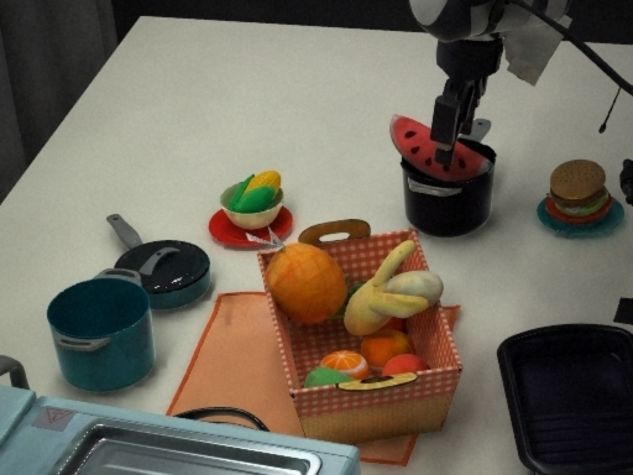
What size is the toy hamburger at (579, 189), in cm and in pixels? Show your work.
True size: about 7.9 cm
Opposite edges: (579, 159), (579, 224)
Size in the image = 224 - 159 = 65 px
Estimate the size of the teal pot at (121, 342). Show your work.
True size: about 11.4 cm
Opposite edges: (53, 344), (152, 319)
Size in the image = sqrt((152 - 53)^2 + (344 - 319)^2) = 102 px
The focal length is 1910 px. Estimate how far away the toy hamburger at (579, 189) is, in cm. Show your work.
Distance from the camera = focal length * true size / size in the image = 1910 * 7.9 / 65 = 232.1 cm
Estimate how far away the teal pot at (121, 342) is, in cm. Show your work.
Distance from the camera = focal length * true size / size in the image = 1910 * 11.4 / 102 = 213.5 cm
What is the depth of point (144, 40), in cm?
282.4
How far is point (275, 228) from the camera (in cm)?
236.8
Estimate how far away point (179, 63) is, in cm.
275.4
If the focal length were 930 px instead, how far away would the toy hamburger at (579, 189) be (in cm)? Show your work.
Distance from the camera = focal length * true size / size in the image = 930 * 7.9 / 65 = 113.0 cm
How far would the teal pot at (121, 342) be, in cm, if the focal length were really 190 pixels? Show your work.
Distance from the camera = focal length * true size / size in the image = 190 * 11.4 / 102 = 21.2 cm
